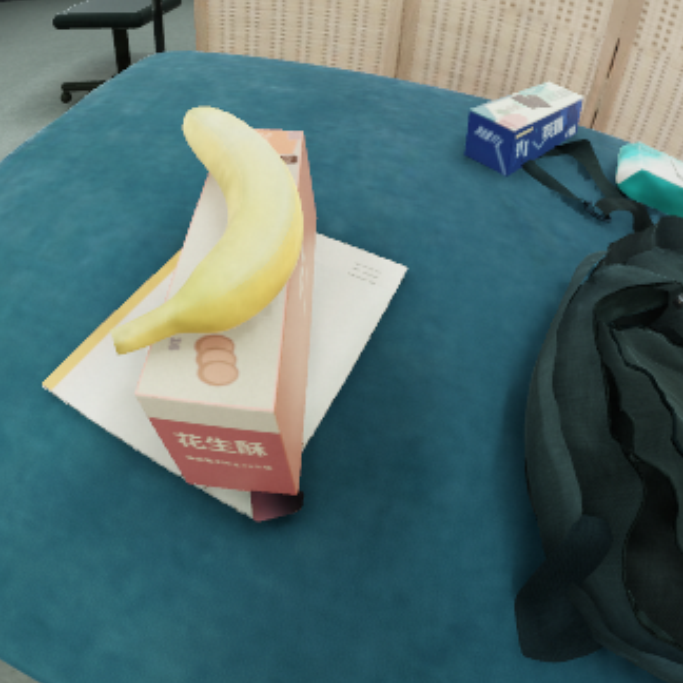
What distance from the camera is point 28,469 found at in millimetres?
234

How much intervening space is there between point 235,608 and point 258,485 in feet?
0.197

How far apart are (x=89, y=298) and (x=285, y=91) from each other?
0.380m

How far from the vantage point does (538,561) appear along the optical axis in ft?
0.799

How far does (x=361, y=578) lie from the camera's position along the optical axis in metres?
0.230

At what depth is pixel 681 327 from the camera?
12.23 inches

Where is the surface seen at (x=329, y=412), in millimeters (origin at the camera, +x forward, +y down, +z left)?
(288, 39, 6)

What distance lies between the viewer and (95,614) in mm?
196

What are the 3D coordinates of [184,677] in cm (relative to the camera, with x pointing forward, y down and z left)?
(18.6, 14.9, 6.0)

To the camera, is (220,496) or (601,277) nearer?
(220,496)

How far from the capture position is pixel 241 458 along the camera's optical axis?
220 mm

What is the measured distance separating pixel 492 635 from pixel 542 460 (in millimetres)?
89

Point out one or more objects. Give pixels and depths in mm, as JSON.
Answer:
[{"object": "white notebook", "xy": [336, 325], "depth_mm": 325}, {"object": "yellow banana", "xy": [262, 249], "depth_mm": 203}, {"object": "snack box", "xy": [498, 133], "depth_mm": 463}]

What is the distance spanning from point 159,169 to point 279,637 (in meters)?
0.388

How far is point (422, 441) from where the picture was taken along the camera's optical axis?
11.16 inches

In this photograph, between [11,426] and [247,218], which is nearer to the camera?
[247,218]

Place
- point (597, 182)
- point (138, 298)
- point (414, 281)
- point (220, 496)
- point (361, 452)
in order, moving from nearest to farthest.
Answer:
1. point (220, 496)
2. point (361, 452)
3. point (138, 298)
4. point (414, 281)
5. point (597, 182)

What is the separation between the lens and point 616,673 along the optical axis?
8.06 inches
